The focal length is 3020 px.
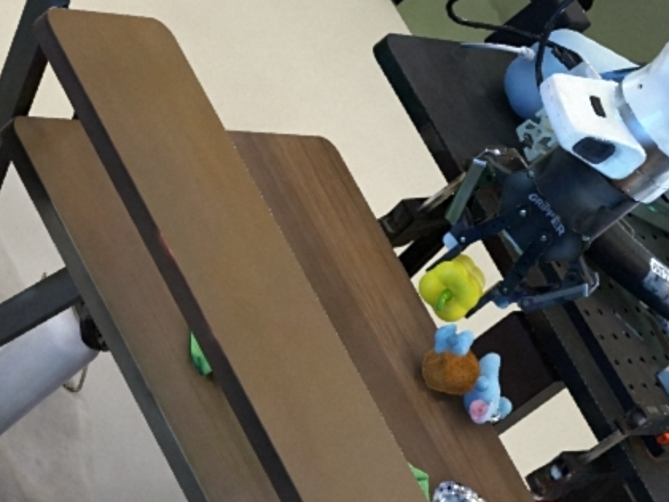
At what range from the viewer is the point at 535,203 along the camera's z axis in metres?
2.351

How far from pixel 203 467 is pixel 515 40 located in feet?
3.020

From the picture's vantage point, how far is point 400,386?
2459 millimetres

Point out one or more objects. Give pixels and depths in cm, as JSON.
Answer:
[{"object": "plush toy", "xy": [478, 389], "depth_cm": 249.1}, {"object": "yellow pepper", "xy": [454, 301], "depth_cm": 239.3}]

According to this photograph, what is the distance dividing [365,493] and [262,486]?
176 mm

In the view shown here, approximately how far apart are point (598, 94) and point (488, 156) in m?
0.118

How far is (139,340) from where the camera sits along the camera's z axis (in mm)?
2203

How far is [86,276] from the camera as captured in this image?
2206 mm

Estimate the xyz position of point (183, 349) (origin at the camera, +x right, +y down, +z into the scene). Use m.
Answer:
(-0.112, 0.073, 2.242)

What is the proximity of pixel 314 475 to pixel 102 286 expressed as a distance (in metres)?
0.275

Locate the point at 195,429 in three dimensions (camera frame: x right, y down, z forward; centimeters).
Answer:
(-10.1, 12.9, 219.0)

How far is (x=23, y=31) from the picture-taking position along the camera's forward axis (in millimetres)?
2191

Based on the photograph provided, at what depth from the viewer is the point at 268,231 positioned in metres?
2.162

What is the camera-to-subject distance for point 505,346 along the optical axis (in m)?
2.710

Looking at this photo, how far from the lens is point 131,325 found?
86.86 inches
